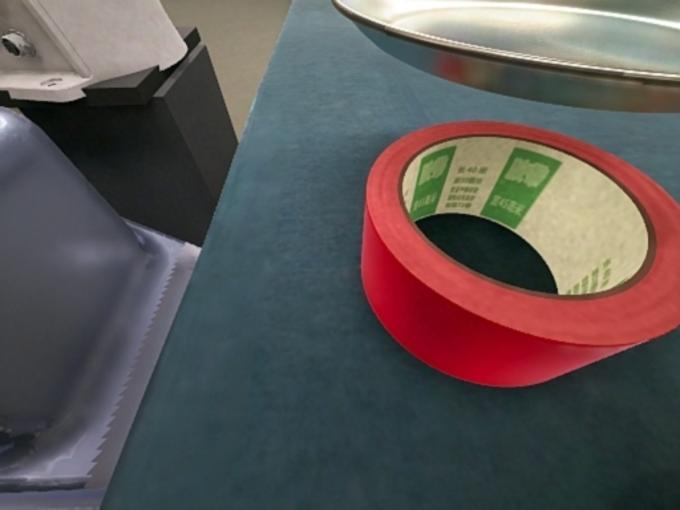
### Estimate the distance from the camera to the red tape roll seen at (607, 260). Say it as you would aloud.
ninety-seven millimetres

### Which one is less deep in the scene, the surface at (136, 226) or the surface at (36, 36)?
the surface at (36, 36)

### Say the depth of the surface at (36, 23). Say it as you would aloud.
two hundred thirteen millimetres

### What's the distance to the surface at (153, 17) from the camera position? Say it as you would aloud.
two hundred fifty-six millimetres

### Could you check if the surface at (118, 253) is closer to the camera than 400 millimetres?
yes

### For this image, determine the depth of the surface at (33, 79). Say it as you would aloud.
two hundred forty millimetres

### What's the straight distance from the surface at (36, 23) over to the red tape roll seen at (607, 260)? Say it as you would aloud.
three hundred eighty-eight millimetres

